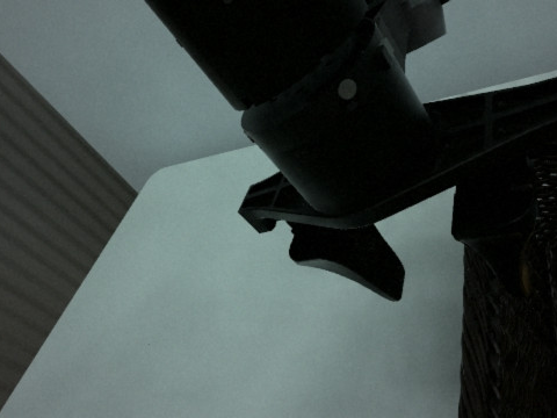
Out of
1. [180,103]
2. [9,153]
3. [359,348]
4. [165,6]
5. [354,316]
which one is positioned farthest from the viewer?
[9,153]

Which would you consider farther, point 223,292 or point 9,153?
point 9,153

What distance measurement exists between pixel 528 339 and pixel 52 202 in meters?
1.774

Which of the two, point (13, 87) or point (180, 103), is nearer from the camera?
point (180, 103)

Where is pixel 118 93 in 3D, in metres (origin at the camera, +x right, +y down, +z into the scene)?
(-0.274, -0.197, 0.654)

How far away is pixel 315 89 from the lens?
0.122 m

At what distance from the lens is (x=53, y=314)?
1592 millimetres

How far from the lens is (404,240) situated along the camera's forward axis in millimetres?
387

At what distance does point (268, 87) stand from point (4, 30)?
2.327 feet

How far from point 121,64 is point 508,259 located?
24.20 inches

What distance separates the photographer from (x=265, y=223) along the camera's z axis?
203 mm

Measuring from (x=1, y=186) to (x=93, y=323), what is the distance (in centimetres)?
126.5

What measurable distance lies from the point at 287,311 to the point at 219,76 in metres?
0.308

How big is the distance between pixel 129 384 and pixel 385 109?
42.3cm

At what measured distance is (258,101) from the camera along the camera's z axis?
12.4 centimetres

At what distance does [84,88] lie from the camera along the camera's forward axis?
2.185 feet

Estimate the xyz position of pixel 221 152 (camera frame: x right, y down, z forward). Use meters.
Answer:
(-0.105, -0.102, 0.703)

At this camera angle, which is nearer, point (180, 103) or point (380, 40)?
point (380, 40)

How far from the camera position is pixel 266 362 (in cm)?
36.6

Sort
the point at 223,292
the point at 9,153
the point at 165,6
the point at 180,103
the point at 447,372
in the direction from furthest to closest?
the point at 9,153 > the point at 180,103 > the point at 223,292 > the point at 447,372 > the point at 165,6

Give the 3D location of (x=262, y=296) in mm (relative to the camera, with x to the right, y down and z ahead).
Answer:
(-18, 95, 421)

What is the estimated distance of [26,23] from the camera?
1.935 feet

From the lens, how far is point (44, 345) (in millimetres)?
545
